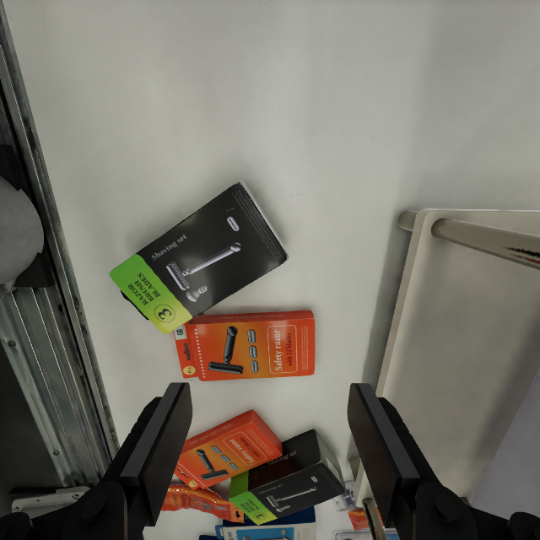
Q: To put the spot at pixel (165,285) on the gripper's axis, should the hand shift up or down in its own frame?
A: down
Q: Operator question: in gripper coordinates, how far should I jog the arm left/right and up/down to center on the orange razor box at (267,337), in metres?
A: 0.004 m to the left, then 0.107 m down
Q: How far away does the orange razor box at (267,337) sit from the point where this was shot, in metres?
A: 0.334 m
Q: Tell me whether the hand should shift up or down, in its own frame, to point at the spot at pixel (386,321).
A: down
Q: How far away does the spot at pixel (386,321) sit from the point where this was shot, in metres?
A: 0.358 m
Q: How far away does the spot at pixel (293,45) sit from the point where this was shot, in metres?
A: 0.243 m
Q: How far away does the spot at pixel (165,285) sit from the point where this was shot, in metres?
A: 0.272 m
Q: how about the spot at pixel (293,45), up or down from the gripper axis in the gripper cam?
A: up
